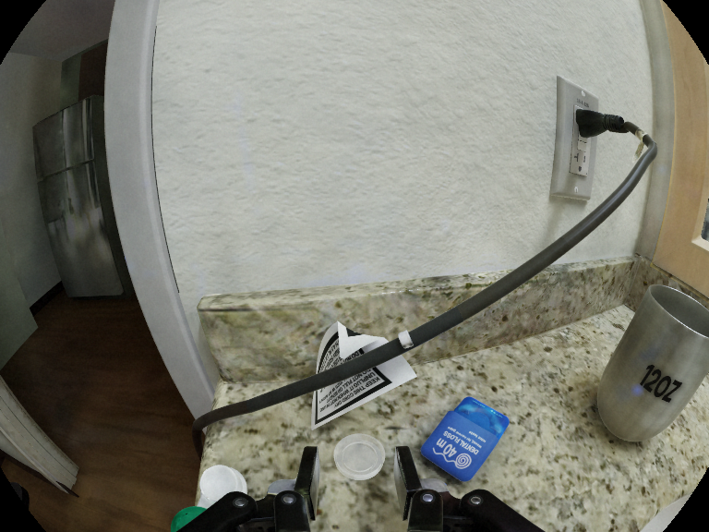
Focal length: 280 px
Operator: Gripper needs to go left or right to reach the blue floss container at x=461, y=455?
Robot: Right.
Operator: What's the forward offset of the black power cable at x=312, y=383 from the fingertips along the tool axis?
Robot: Roughly 0.6 cm.
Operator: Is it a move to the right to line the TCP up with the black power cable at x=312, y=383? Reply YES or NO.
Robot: NO.
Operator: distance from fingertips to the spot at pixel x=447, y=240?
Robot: Roughly 16.2 cm.
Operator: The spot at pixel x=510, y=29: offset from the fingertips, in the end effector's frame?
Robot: 12.3 cm to the right / 29.1 cm up / 1.3 cm forward.
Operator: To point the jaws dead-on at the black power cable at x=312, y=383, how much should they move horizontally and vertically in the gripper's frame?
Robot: 2.3 cm to the left / 4.3 cm up.
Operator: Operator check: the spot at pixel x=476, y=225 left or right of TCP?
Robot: Right.
